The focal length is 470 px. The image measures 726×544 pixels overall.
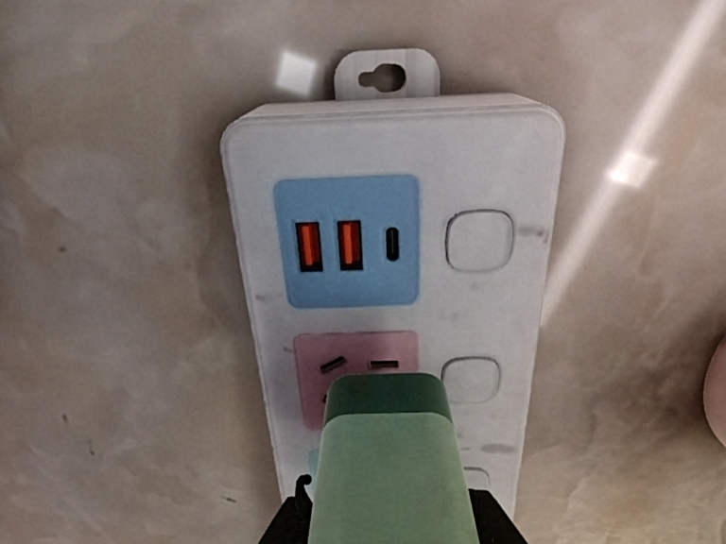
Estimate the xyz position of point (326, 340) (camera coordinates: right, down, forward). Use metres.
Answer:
(-0.010, 0.018, 0.126)

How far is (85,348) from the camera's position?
0.17 m

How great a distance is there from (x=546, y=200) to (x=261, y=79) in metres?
0.08

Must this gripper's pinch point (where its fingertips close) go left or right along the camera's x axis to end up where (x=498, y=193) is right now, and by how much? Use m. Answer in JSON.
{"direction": "right", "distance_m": 0.026}

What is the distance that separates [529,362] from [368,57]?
9.2 cm

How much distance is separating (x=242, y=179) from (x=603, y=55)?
3.90 inches

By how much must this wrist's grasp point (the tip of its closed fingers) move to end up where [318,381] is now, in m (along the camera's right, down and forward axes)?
(-0.018, -0.019, 0.039)

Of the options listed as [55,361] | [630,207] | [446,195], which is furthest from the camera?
[55,361]

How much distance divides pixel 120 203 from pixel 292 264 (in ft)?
0.21

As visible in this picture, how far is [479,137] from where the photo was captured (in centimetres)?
10.3

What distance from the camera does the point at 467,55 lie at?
124mm

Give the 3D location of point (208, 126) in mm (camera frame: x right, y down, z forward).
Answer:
(-44, -41, 133)

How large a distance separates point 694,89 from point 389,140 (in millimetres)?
89

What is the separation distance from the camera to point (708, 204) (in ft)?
0.46

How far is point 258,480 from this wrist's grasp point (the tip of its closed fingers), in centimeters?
11.7

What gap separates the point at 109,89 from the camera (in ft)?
0.42

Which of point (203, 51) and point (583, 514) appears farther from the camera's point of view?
point (583, 514)

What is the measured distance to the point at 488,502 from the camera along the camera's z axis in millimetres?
86

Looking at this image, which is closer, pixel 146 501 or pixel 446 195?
pixel 446 195

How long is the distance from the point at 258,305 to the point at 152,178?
2.12 inches

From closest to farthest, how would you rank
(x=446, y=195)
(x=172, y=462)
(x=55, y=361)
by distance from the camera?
(x=446, y=195) → (x=55, y=361) → (x=172, y=462)

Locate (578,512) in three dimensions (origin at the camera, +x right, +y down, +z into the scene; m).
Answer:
(0.091, 0.102, 0.199)

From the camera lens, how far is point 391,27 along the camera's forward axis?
12.1 centimetres

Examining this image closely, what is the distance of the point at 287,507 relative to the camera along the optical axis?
89 mm

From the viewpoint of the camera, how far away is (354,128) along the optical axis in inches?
4.03

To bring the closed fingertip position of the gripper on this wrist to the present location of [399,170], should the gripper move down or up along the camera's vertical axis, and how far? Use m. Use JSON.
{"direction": "up", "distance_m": 0.073}

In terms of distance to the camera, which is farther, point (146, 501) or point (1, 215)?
point (146, 501)
